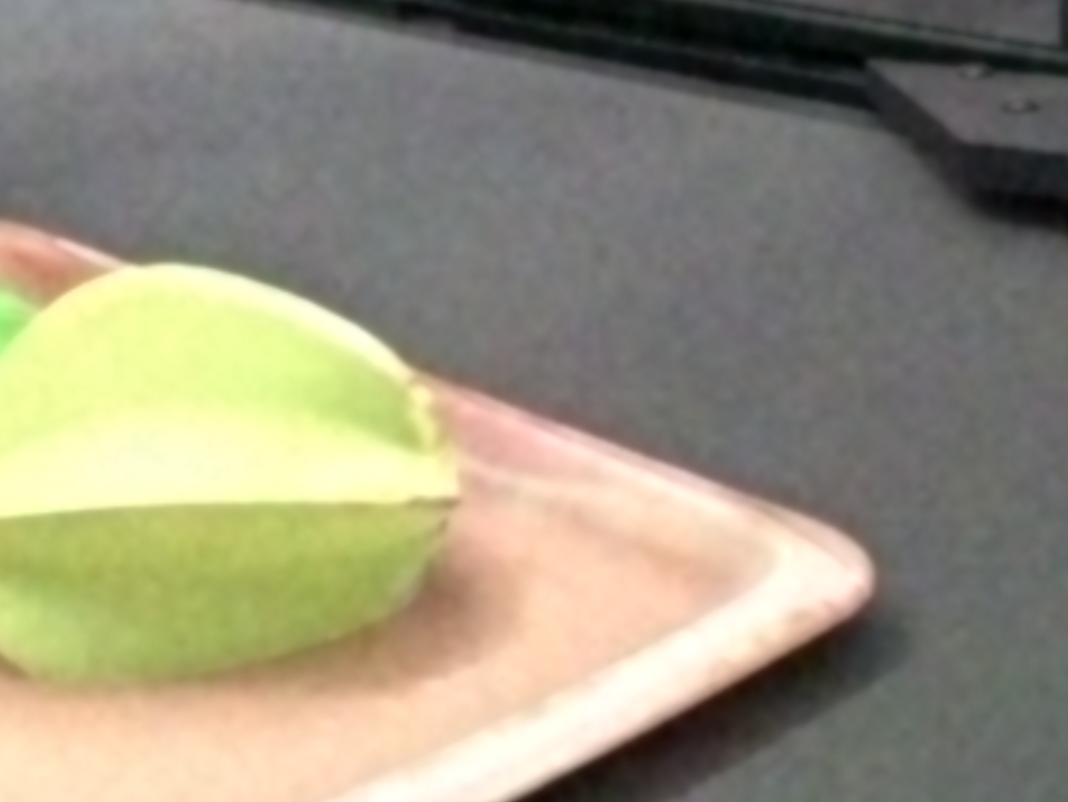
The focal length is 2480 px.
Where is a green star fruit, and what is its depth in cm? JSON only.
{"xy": [135, 529], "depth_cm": 30.8}
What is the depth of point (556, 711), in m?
0.29
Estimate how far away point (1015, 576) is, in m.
0.34
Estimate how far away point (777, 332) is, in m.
0.44
